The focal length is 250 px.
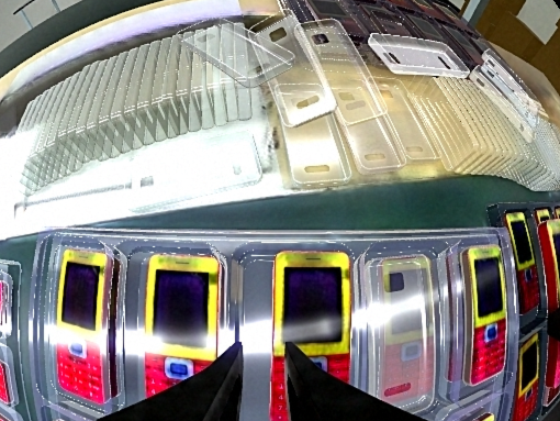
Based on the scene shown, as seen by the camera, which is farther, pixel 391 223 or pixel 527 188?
pixel 527 188

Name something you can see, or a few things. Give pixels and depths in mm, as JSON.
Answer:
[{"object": "clear case", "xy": [193, 176], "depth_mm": 211}]

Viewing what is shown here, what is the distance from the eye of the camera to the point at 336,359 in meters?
0.138

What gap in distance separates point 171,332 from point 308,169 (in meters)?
0.173

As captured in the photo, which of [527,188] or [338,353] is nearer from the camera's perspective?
[338,353]

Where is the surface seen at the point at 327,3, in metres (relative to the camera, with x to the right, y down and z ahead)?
(0.076, -0.303, 0.273)

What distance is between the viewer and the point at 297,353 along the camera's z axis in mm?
78

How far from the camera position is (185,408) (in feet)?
0.122

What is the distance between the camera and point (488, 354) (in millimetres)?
136

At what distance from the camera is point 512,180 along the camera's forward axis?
0.247 m

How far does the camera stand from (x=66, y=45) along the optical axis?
0.320 m

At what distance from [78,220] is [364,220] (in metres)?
0.274

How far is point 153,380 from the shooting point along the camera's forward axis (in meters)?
0.123

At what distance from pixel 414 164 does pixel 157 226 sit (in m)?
0.260

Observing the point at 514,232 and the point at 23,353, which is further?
the point at 514,232

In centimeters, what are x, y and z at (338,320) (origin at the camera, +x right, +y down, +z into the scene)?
(3.9, 7.1, 14.8)

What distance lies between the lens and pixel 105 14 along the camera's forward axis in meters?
0.368

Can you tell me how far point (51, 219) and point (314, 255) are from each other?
271 mm
